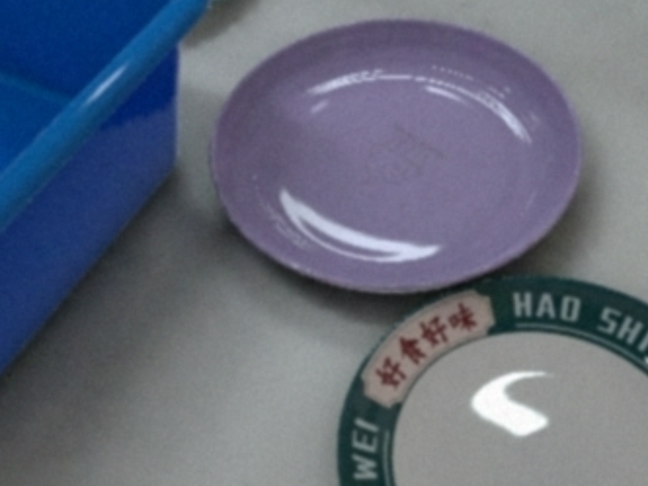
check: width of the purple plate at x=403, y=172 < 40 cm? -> Yes.
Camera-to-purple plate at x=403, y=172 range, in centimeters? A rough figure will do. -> 58
